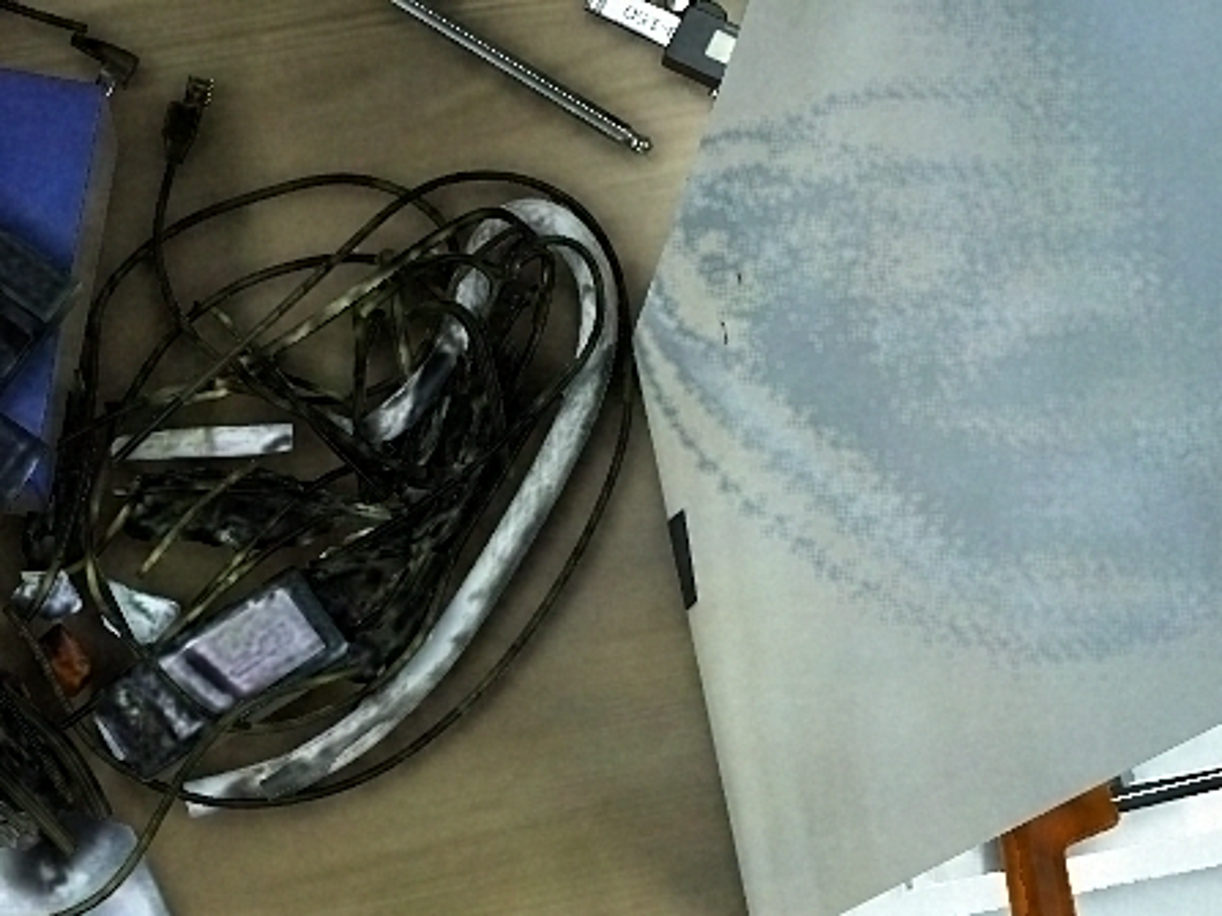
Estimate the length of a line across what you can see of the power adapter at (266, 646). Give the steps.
Physical size ≈ 7.1 cm
Edges: (188, 696), (326, 609)
Size in the image = √((326 - 188)² + (696 - 609)²) = 163 px
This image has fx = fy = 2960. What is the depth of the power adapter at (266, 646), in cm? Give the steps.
Distance from the camera = focal length × physical size / size in the image = 2960 × 7.1 / 163 = 128.9 cm
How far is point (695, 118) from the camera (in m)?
1.412
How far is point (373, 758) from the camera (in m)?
1.330
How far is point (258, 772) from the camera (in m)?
1.307
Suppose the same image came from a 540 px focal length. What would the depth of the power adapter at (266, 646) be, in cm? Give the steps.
Distance from the camera = focal length × physical size / size in the image = 540 × 7.1 / 163 = 23.5 cm
